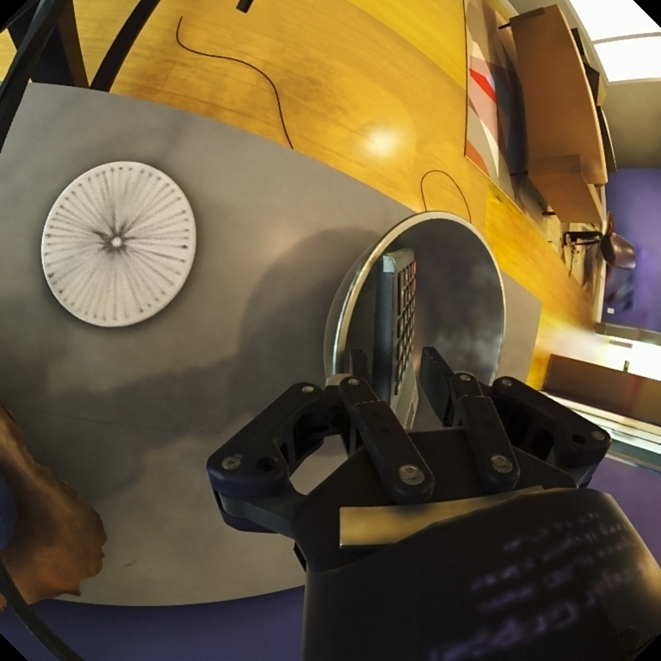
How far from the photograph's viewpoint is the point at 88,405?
0.158 m

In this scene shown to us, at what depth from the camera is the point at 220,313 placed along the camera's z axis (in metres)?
0.201

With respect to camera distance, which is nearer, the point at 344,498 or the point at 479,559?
the point at 479,559

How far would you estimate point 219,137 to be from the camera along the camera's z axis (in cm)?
17.6

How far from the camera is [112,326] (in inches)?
6.16

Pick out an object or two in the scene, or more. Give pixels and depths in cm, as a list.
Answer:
- white round coaster (96,232): 14.1 cm
- silver calculator (399,395): 20.8 cm

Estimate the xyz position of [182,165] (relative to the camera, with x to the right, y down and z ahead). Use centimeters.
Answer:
(-9.8, -10.9, 16.8)

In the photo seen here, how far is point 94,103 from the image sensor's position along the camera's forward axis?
123mm

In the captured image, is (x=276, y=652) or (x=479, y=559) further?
(x=276, y=652)

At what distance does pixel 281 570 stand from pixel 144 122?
1.398ft

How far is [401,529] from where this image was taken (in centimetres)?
5.6

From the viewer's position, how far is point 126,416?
0.174 metres

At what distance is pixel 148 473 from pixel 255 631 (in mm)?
218

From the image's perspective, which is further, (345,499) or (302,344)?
(302,344)

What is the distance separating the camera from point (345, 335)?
0.538 ft

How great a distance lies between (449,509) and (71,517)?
0.213 meters

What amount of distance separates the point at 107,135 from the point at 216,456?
0.206 meters

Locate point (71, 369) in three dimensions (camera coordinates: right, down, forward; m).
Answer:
(-0.168, 0.025, 0.150)
